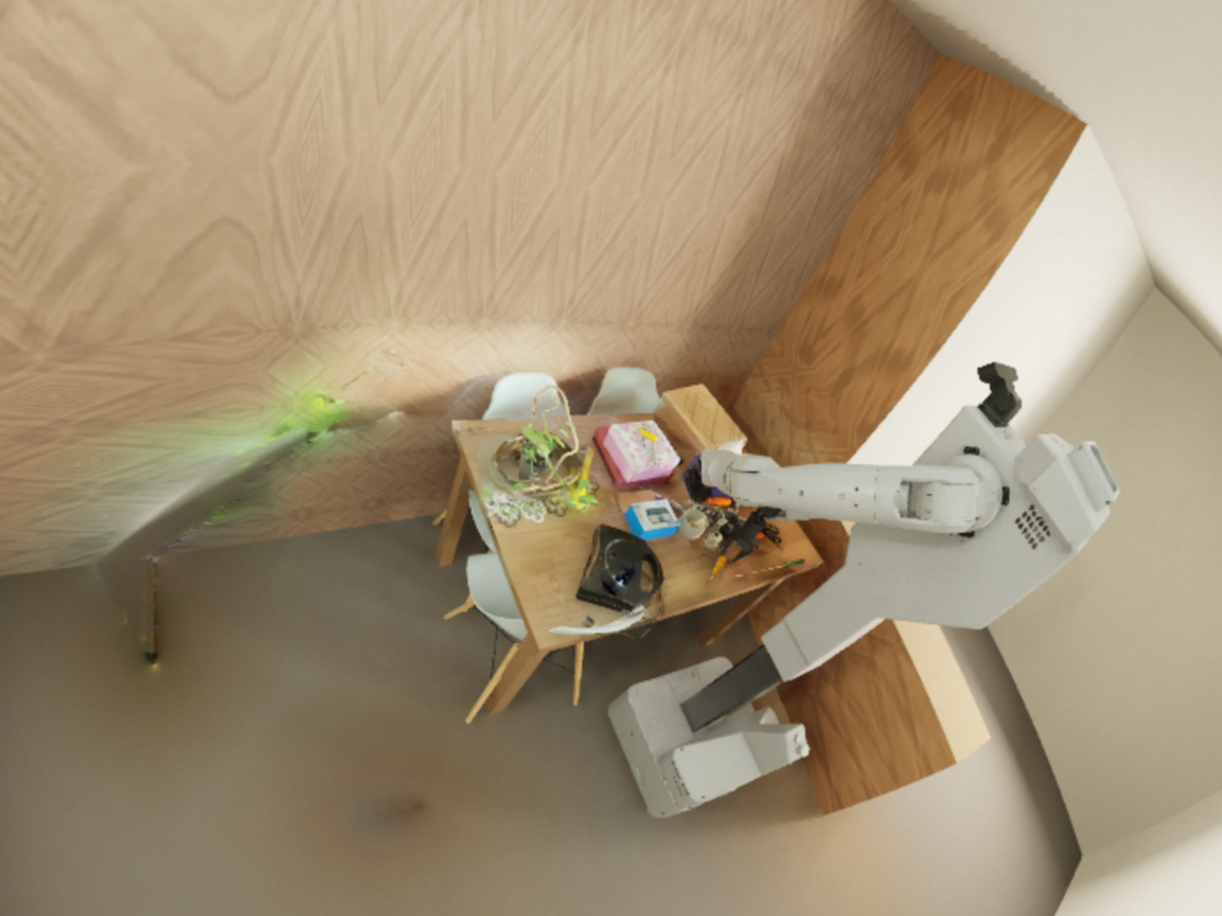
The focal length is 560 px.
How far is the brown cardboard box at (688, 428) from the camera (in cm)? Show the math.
Real size ~ 23.2 cm
Edge pixels: (671, 441), (720, 406)
Apparent size = sqrt((720 - 671)**2 + (441 - 406)**2) = 60 px
Depth = focal length * real size / apparent size = 560 * 23.2 / 60 = 216.5 cm
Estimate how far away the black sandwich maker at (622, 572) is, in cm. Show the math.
Real size ~ 22.0 cm
Edge pixels: (587, 560), (661, 585)
Apparent size = sqrt((661 - 587)**2 + (585 - 560)**2) = 78 px
Depth = focal length * real size / apparent size = 560 * 22.0 / 78 = 157.9 cm
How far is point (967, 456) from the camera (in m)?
0.902
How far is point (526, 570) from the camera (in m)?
1.460
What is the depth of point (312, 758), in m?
1.530
